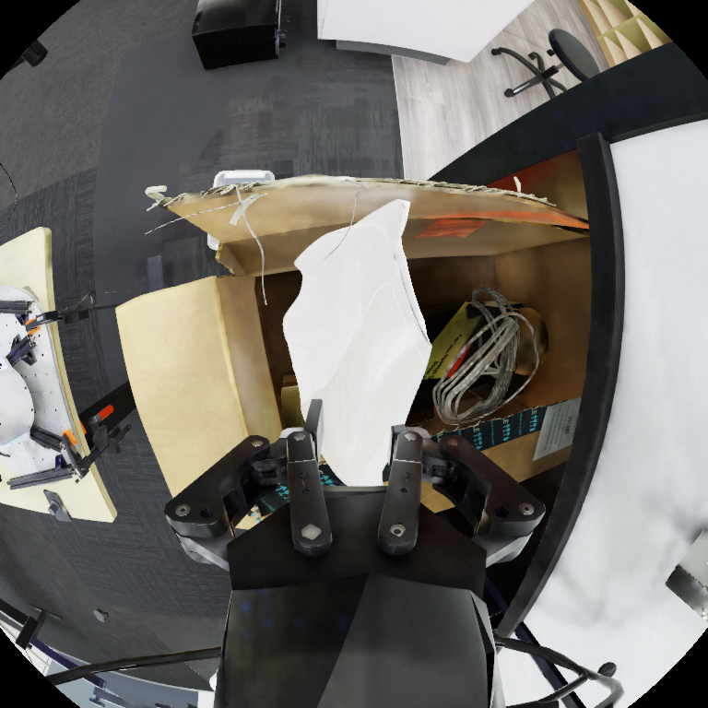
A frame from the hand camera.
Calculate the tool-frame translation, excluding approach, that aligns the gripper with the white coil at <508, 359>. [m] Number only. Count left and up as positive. [-0.177, -0.022]
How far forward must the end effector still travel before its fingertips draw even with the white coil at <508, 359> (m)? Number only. 0.143
